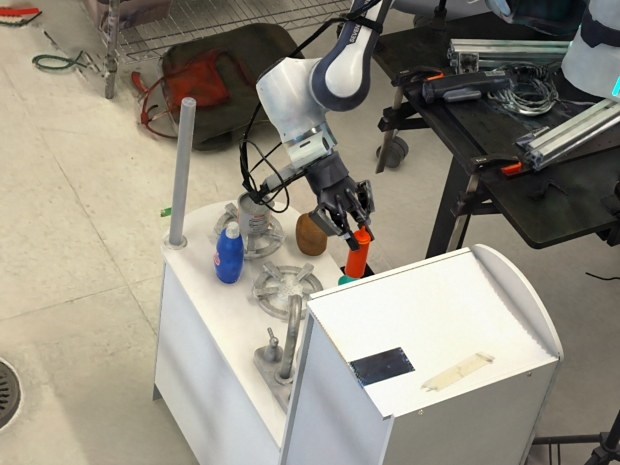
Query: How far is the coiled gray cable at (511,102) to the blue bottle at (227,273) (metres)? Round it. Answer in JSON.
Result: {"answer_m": 0.6}
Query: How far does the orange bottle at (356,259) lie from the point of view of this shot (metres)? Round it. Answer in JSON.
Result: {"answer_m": 2.6}
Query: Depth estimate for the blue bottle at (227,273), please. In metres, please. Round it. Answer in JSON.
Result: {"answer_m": 2.7}
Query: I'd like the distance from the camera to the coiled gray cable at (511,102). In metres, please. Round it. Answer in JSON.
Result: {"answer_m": 2.7}
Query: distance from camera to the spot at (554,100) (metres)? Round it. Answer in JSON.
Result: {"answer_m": 2.7}
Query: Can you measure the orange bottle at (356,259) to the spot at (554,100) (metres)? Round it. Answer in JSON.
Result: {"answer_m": 0.5}
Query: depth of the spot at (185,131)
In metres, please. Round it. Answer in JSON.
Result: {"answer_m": 2.6}
